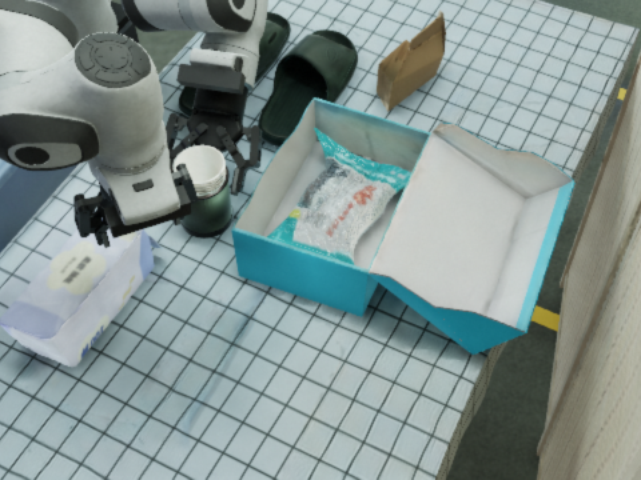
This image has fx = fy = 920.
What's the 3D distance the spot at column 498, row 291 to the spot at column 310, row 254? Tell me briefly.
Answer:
Roughly 0.28 metres.
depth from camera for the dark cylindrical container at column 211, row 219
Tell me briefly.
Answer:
1.35 metres or so.
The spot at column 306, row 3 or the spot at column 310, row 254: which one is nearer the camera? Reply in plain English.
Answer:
The spot at column 310, row 254, by the look of it.
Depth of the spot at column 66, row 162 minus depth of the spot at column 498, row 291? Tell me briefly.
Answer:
My estimate is -0.35 metres.
